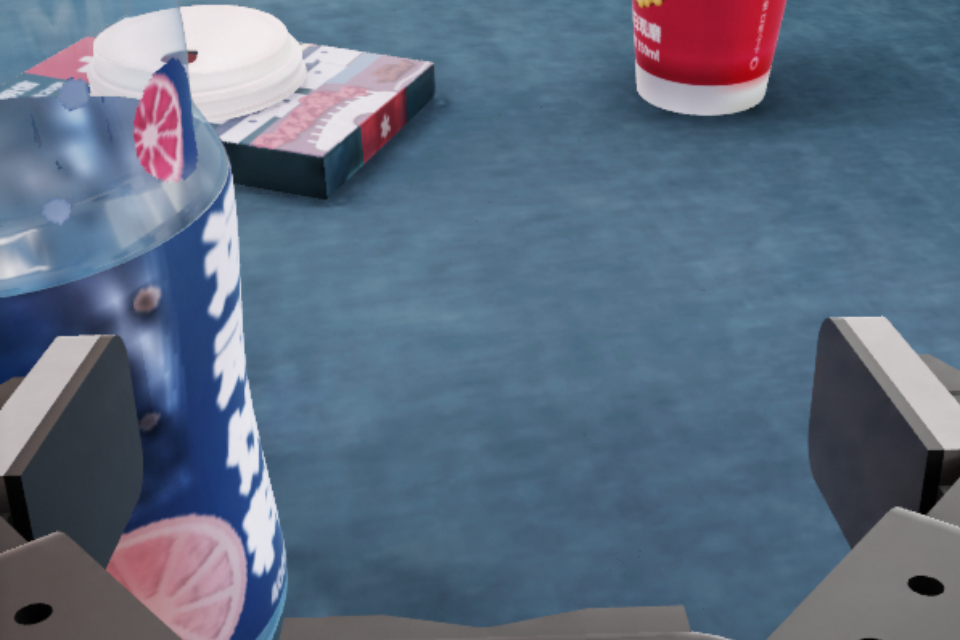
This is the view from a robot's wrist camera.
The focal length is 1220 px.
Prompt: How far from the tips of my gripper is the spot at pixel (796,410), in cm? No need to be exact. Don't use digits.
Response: nineteen centimetres

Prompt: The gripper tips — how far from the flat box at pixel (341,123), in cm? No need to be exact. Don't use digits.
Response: thirty-one centimetres

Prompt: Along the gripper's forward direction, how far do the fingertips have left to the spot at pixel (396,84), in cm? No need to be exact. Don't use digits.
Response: thirty-four centimetres

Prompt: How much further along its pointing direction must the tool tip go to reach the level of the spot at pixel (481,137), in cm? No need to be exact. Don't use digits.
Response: thirty-three centimetres

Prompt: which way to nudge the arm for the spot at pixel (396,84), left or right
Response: left

